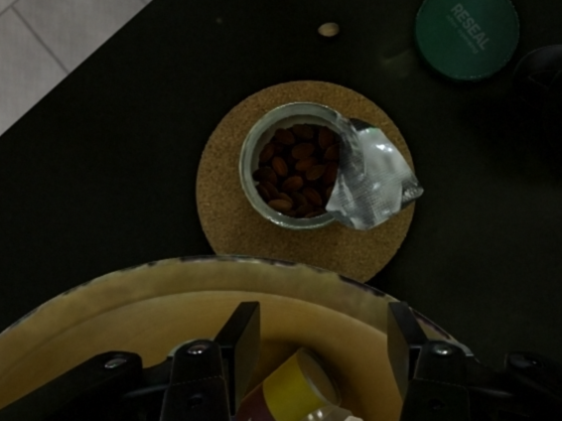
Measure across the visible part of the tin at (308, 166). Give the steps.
Real size ~ 11.3 cm
Opposite edges: (239, 166), (409, 166)
Apparent size = 409 - 239 = 170 px
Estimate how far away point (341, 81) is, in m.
0.312
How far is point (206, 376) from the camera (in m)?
0.081
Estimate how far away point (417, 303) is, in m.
0.306
